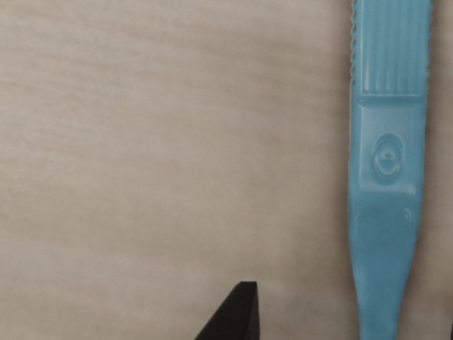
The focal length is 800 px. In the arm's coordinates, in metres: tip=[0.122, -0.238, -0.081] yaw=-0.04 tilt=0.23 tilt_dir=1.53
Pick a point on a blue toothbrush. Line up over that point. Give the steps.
Blue toothbrush: pixel (393, 27)
Spot straight below the gripper: (352, 270)
Gap right in the picture ≈ 0.005 m
Gap up in the picture ≈ 0.044 m
Picture right, in the arm's axes = (cos(yaw), sin(yaw)) = (cos(-0.04), sin(-0.04)) = (0.999, -0.040)
Picture up, in the arm's axes = (-sin(yaw), cos(yaw)) = (0.040, 0.999)
Move = gap right * picture right + gap up * picture up = 0.005 * (0.999, -0.040) + 0.044 * (0.040, 0.999) = (0.007, 0.044) m
Target = tip + move = (0.122, -0.238) + (0.007, 0.044) = (0.129, -0.194) m
Distance to move = sqrt(0.007^2 + 0.044^2) = 0.045 m
Lined up already (within 0.02 m)? 0.045 >= 0.02, so no
